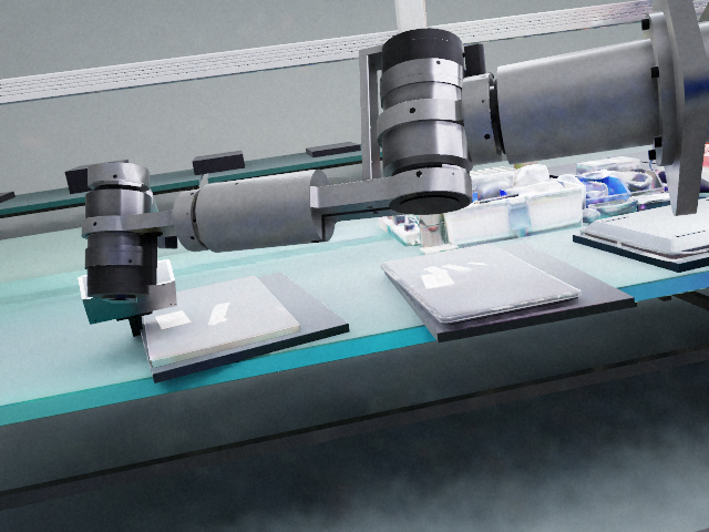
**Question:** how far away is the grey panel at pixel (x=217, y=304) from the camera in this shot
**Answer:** About 4.0 ft.

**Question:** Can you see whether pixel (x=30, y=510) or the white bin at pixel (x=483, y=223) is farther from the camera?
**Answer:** Looks like pixel (x=30, y=510).

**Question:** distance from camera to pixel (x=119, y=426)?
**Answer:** Roughly 8.3 ft.

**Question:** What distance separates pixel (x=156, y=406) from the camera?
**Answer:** Maybe 8.7 ft.

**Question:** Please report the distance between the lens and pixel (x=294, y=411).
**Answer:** Estimated at 8.1 ft.

